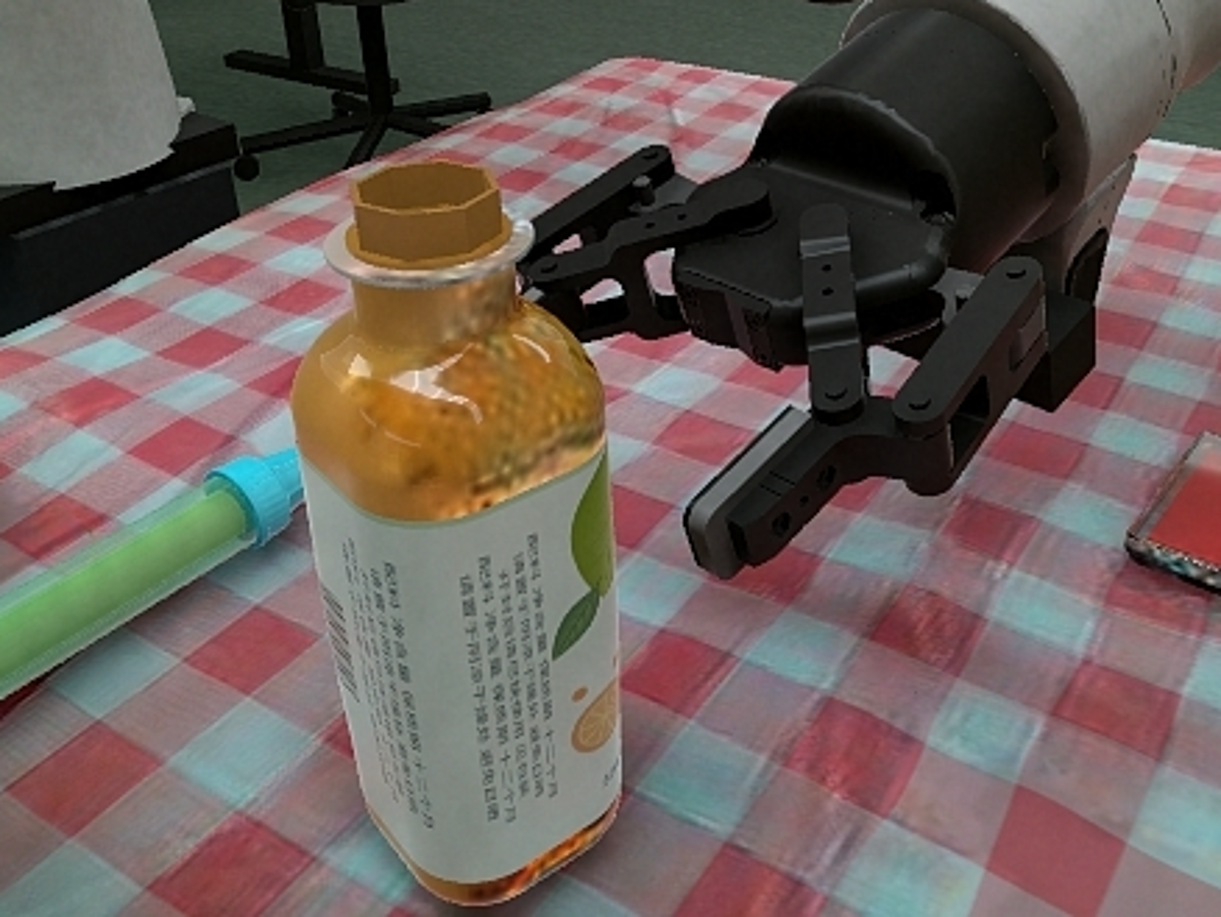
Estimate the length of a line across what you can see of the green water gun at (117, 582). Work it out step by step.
Physical size ≈ 2.6 cm
Endpoints: (94, 543), (136, 613)
Size in the image = √((136 − 94)² + (613 − 543)²) = 82 px
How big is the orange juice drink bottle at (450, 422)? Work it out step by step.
Physical size ≈ 17.6 cm
Endpoints: (410, 162), (523, 891)
Size in the image = √((523 − 410)² + (891 − 162)²) = 738 px
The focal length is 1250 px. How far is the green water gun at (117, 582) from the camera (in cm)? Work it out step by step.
Distance = focal length × physical size ÷ size in the image = 1250 × 2.6 ÷ 82 = 39.6 cm
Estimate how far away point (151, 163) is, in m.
0.744
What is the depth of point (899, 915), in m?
0.315
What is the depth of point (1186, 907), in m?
0.316
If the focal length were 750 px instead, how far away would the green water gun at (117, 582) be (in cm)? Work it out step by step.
Distance = focal length × physical size ÷ size in the image = 750 × 2.6 ÷ 82 = 23.8 cm
